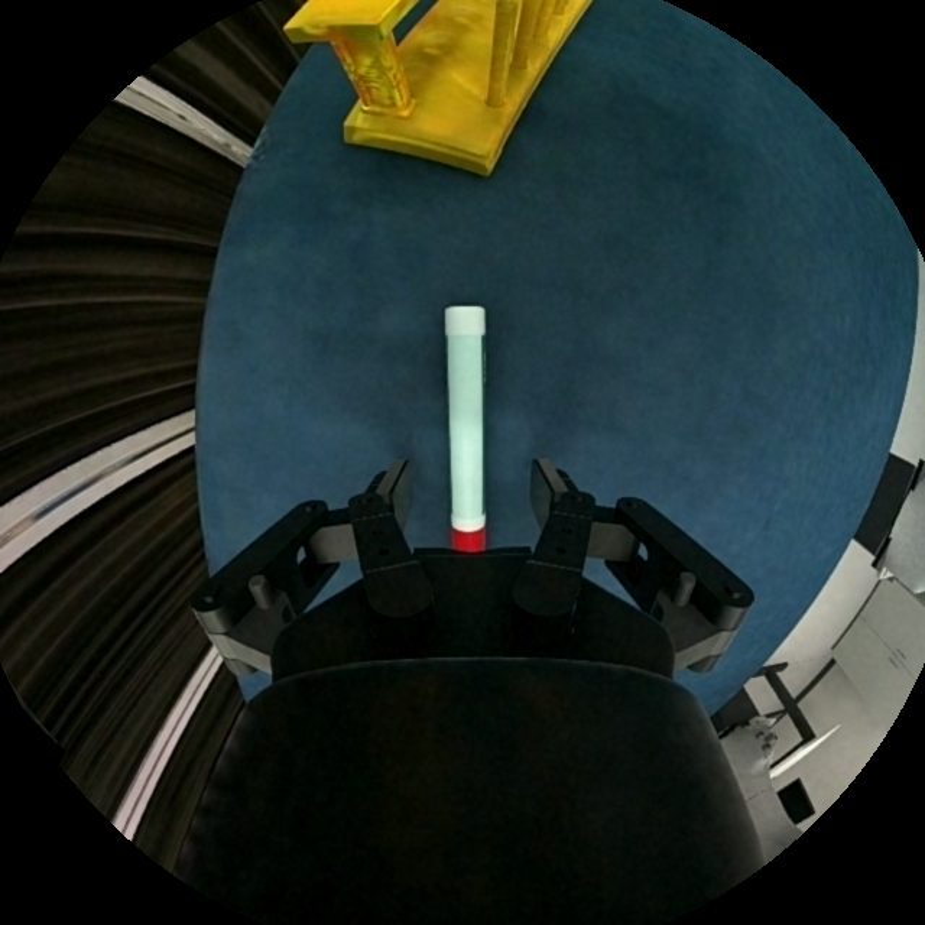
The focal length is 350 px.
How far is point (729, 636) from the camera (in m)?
0.058
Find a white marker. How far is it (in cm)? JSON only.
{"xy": [467, 445], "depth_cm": 15.2}
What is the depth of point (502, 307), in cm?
14.7
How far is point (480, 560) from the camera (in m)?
0.083
